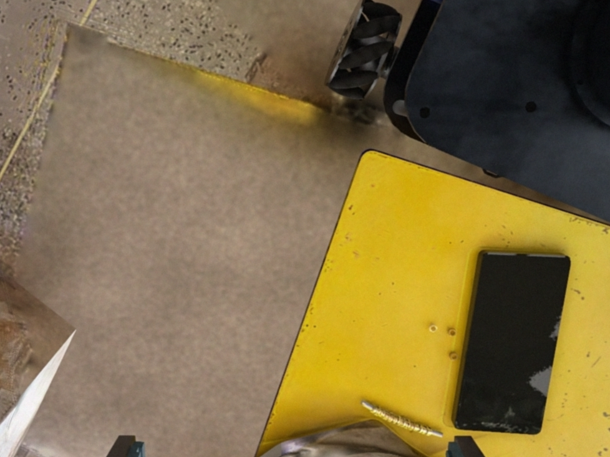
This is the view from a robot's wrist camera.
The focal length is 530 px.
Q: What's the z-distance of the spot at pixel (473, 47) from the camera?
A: 60.8 centimetres
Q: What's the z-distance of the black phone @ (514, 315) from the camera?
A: 41.5 centimetres
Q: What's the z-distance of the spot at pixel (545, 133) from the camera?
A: 63.9 centimetres
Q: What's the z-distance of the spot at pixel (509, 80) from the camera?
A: 62.0 centimetres
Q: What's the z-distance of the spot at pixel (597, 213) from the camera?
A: 66.9 centimetres
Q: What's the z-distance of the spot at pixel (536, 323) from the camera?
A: 41.8 centimetres
